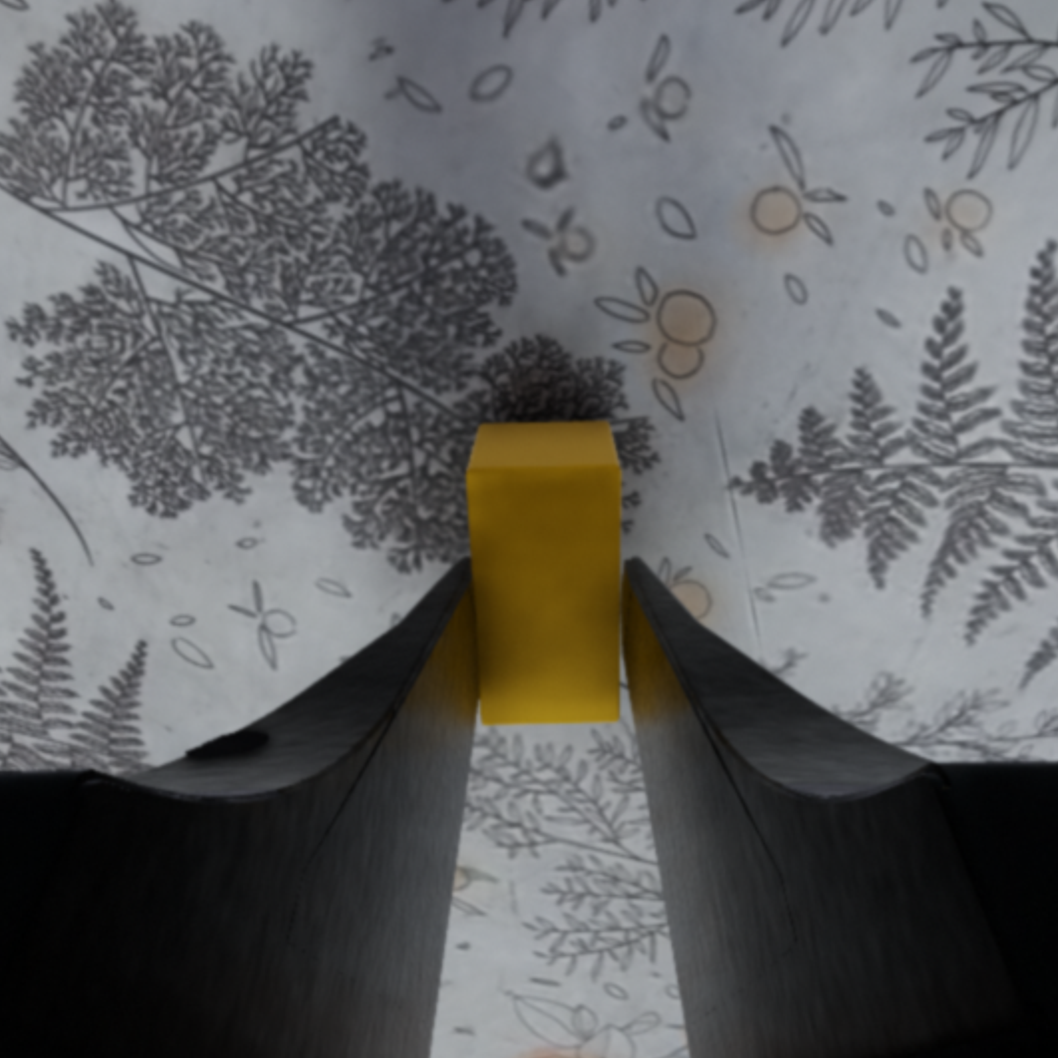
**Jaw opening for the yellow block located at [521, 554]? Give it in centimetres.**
2.5 centimetres

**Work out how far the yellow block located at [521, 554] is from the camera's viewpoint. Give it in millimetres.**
132 millimetres

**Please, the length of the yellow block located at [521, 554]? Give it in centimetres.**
5.4 centimetres

